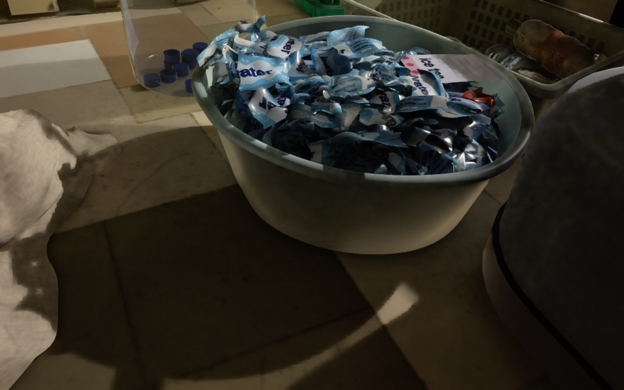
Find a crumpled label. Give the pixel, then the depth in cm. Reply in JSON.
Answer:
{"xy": [336, 89], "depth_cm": 60.7}

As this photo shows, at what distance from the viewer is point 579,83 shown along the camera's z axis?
503 millimetres

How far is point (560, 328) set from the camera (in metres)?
0.455

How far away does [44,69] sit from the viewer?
100.0 cm

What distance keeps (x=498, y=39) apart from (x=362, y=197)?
690mm

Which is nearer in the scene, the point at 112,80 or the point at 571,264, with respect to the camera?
the point at 571,264

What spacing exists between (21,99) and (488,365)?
827 mm

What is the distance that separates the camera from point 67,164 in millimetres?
730

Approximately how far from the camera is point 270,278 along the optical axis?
0.621 meters

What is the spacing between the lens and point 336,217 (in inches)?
23.76

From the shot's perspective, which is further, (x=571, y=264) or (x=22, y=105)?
(x=22, y=105)

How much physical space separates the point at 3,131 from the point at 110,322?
0.273 metres

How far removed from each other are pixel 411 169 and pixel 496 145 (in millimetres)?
179

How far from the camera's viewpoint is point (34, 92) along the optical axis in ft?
3.044

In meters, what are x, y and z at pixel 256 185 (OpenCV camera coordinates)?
(-0.065, -0.011, 0.638)

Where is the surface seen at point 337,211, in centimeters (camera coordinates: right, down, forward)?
(2.8, 1.8, 59.4)

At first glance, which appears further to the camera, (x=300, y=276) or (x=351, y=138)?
(x=300, y=276)

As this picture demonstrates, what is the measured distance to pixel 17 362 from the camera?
0.498m
